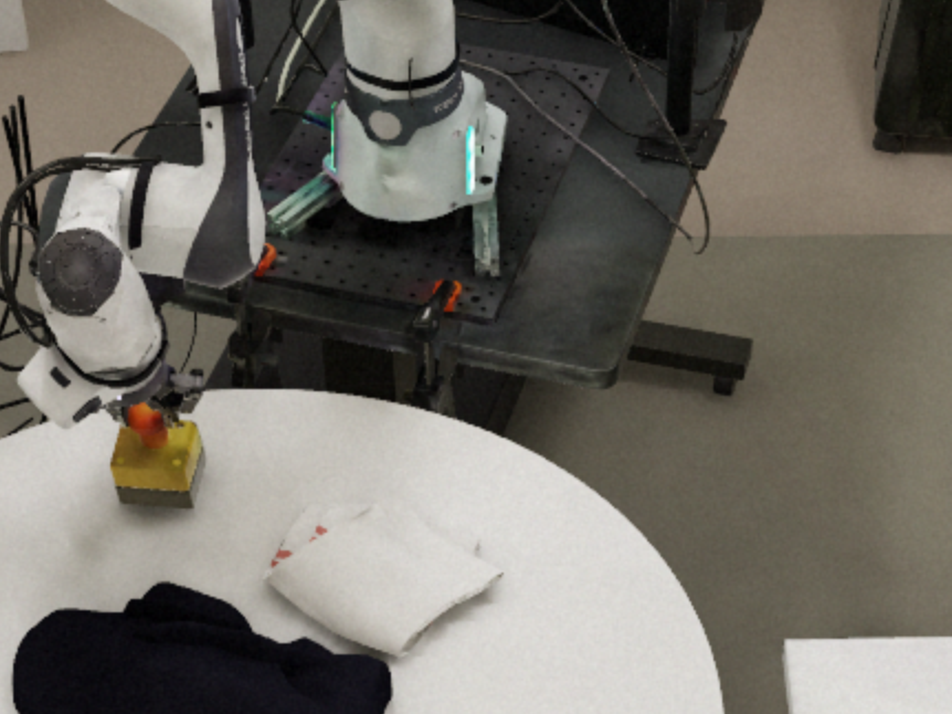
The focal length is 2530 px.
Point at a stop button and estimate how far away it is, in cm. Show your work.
Position in the image: (142, 445)
Endpoints: (115, 448), (202, 471)
Size in the image = √((202 - 115)² + (471 - 448)²) = 90 px
Physical size ≈ 8.7 cm
Depth = focal length × physical size / size in the image = 2530 × 8.7 / 90 = 244.6 cm
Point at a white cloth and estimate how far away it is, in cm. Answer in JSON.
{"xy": [354, 571], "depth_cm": 233.8}
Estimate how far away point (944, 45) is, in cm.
397.9
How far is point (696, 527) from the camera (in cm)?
353.1
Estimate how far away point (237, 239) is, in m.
2.142
